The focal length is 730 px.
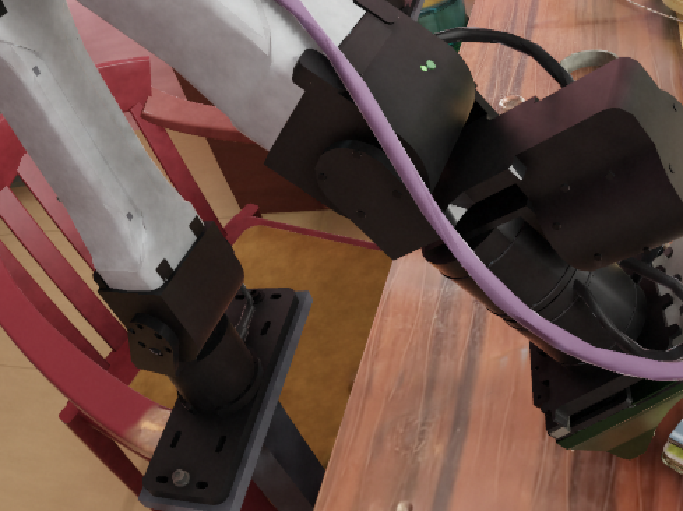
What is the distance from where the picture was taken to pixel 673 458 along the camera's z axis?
0.40 metres

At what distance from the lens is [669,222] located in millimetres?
246

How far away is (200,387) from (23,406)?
1569 millimetres

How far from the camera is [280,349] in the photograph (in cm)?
57.5

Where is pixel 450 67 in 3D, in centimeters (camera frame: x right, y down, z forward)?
(4.5, -7.8, 29.5)

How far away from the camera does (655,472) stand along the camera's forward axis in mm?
411

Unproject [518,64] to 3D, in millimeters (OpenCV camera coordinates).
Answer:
(205, -221, 808)

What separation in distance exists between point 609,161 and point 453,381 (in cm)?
29.7

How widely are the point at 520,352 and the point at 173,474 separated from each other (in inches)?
10.36

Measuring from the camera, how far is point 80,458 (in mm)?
1644

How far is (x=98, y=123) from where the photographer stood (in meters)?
0.39

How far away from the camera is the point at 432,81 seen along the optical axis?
0.28 m

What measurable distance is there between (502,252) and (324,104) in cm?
9.6

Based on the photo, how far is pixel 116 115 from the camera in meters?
0.40

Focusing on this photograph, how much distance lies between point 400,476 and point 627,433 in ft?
0.53

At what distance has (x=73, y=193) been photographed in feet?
1.32

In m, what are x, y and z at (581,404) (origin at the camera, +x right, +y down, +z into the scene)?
(0.118, 0.076, 0.345)
